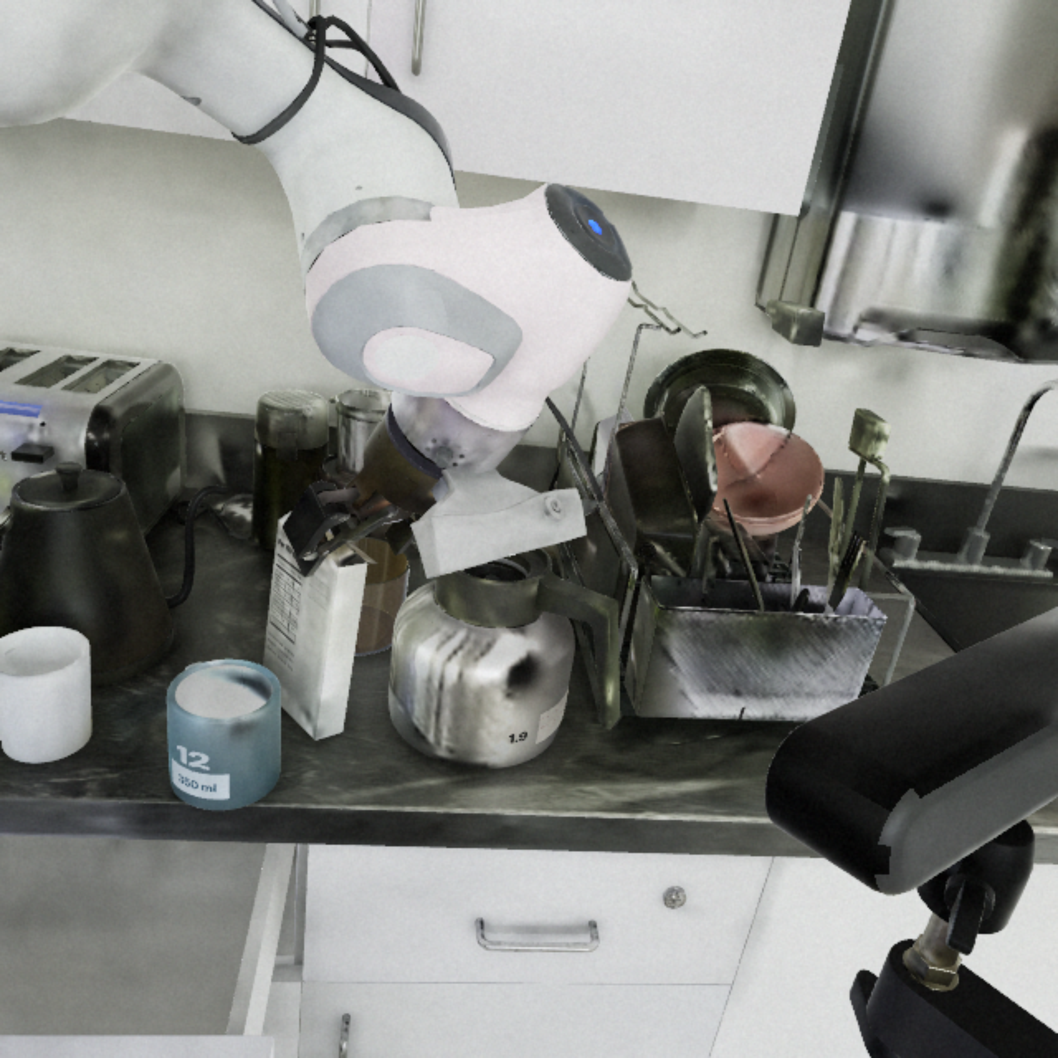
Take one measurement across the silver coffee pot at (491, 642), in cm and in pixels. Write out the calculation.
True size ≈ 21.0 cm
Edge pixels: (388, 695), (618, 630)
Size in the image = √((618 - 388)² + (695 - 630)²) = 239 px
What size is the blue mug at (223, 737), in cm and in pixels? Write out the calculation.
True size ≈ 11.4 cm
Edge pixels: (223, 660), (223, 809)
Size in the image = 809 - 660 = 149 px
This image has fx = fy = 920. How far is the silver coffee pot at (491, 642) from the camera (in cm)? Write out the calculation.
Distance from the camera = focal length · true size / size in the image = 920 · 21.0 / 239 = 80.8 cm
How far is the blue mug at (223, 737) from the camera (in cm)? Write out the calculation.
Distance from the camera = focal length · true size / size in the image = 920 · 11.4 / 149 = 70.4 cm
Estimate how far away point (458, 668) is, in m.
0.741
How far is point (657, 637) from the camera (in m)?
0.762
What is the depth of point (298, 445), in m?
1.035
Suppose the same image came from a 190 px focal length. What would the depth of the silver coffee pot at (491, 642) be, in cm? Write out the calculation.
Distance from the camera = focal length · true size / size in the image = 190 · 21.0 / 239 = 16.7 cm
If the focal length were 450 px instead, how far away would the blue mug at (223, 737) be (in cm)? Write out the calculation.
Distance from the camera = focal length · true size / size in the image = 450 · 11.4 / 149 = 34.4 cm
